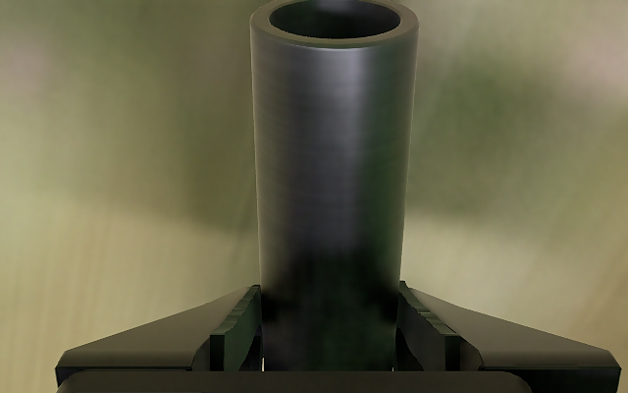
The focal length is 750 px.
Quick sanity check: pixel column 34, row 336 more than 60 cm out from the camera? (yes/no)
no

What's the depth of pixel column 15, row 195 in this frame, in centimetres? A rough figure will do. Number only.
23

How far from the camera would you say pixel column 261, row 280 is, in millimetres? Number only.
168

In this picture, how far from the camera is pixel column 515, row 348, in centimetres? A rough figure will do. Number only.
12

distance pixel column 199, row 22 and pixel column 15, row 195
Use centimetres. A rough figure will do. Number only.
8

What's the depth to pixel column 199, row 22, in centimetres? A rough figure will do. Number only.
21

